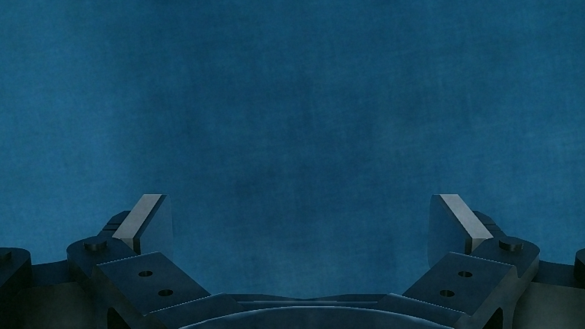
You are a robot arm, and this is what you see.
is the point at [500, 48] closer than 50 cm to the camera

Yes

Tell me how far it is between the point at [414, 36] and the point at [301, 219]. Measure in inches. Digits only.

3.1

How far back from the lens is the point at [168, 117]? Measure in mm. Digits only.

241

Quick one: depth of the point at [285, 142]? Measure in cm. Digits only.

24.3

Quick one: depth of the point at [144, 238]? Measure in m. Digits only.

0.152

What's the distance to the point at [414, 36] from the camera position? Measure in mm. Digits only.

237

